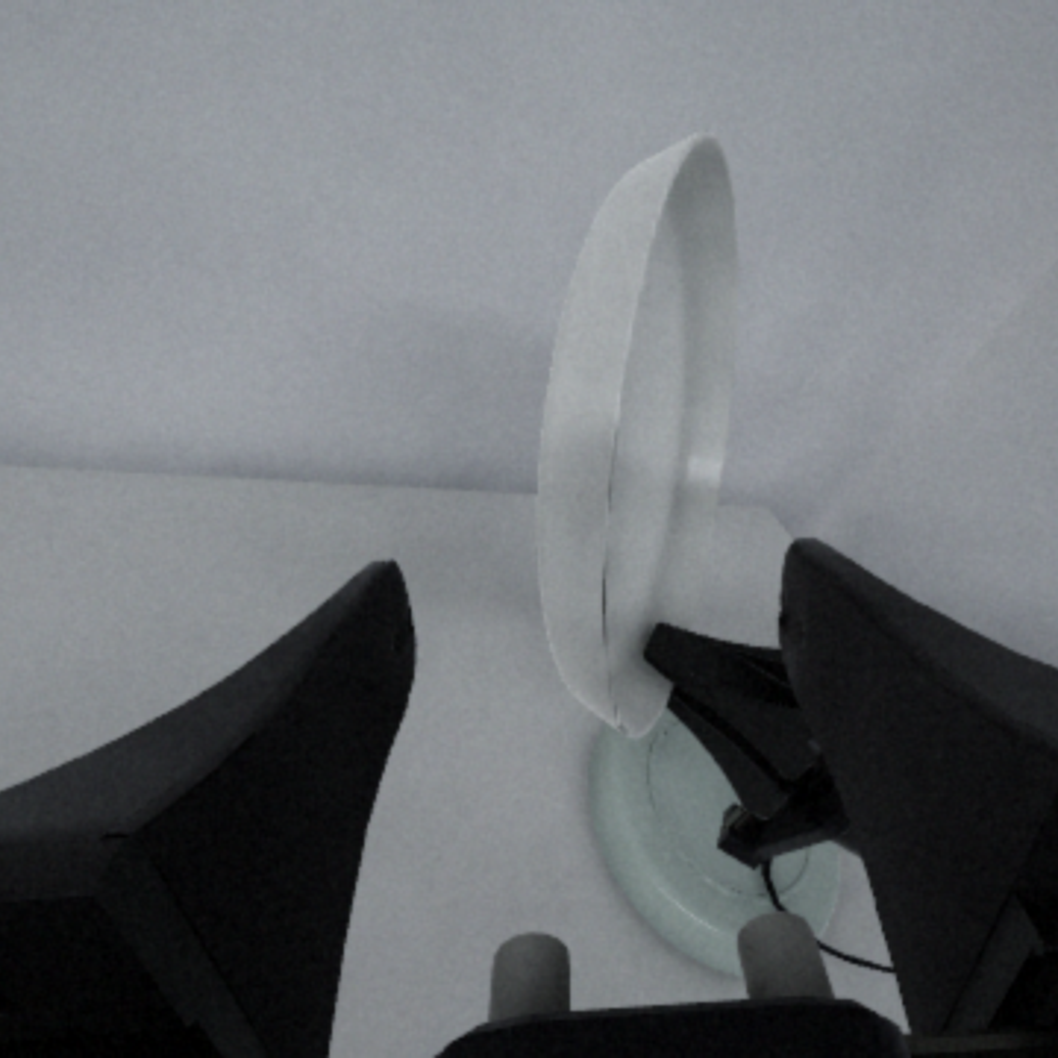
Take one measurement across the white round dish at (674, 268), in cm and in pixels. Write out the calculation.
Physical size ≈ 13.6 cm
Edge pixels: (599, 716), (670, 147)
Size in the image = √((670 − 599)² + (716 − 147)²) = 573 px
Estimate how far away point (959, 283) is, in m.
0.642
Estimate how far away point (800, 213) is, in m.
0.500
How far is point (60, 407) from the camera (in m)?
0.382
